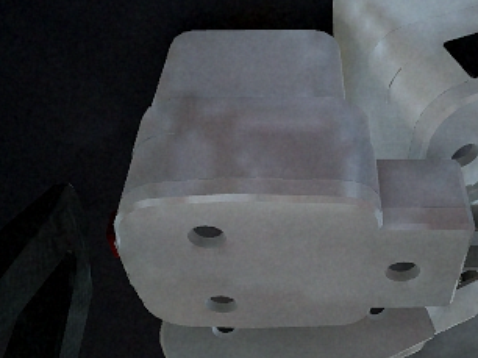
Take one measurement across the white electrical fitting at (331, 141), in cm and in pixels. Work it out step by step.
Actual size ≈ 5.8 cm
Endpoints: (331, 36), (331, 324)
Size in the image = 324 - 36 = 288 px
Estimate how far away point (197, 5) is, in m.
0.13
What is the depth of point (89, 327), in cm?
19.0
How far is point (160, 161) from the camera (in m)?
0.10
